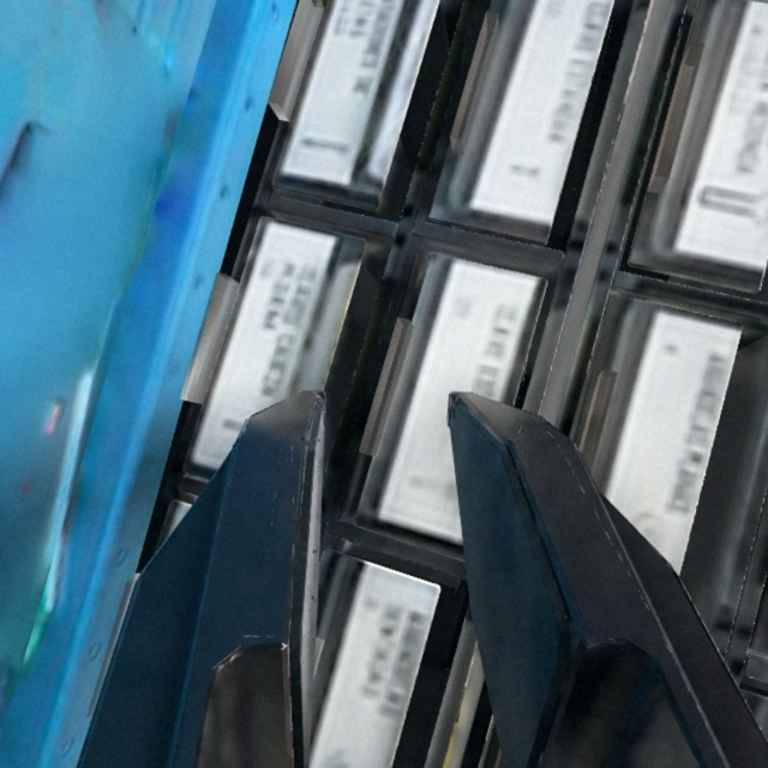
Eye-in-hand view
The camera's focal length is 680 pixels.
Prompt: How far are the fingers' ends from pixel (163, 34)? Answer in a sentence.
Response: Measured from the fingertips, pixel (163, 34) is 2.5 inches away.

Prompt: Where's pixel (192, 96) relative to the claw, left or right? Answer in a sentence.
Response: Pixel (192, 96) is positioned to the gripper's left.

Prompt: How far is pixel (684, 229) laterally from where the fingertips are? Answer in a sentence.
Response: The sideways correction needed to align the end effector with pixel (684, 229) is 1.9 inches to the right.

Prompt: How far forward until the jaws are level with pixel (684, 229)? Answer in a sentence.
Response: To be level with pixel (684, 229), the gripper must still advance 0.6 inches.

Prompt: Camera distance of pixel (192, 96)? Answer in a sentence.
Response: The photo places pixel (192, 96) at a depth of 4.4 inches.

